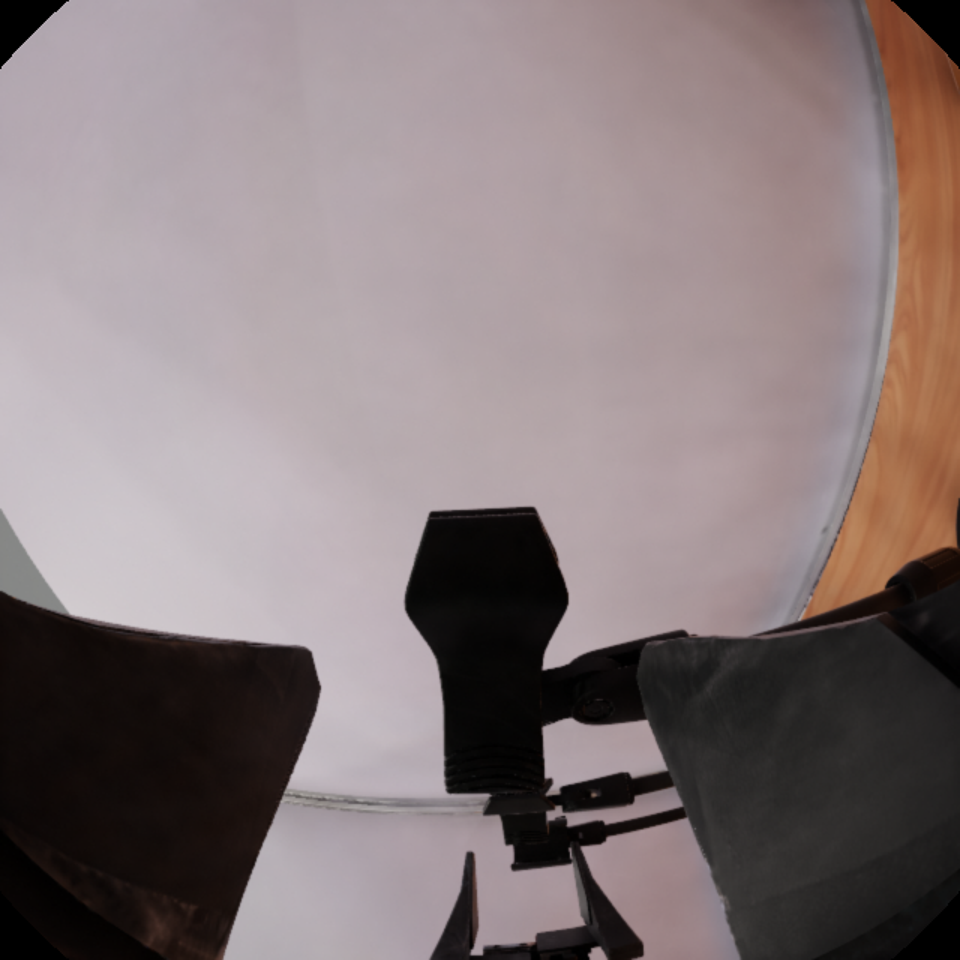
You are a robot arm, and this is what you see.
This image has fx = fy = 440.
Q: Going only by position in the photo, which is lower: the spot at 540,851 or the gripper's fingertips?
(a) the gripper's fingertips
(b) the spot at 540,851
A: (b)
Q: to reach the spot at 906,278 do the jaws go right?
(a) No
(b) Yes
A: (b)
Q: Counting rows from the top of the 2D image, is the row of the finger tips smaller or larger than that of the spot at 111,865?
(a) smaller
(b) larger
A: (a)
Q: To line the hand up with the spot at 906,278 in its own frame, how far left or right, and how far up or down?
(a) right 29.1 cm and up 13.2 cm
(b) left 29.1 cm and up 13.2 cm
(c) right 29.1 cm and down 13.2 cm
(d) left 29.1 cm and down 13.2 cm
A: (a)
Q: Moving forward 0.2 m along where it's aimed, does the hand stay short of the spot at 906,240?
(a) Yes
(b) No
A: (b)
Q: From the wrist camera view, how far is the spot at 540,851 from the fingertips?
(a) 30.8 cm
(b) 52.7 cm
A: (a)
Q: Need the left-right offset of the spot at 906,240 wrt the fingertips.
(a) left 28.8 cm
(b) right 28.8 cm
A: (b)
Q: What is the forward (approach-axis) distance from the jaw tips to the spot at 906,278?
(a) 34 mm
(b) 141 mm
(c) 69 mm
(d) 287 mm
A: (b)
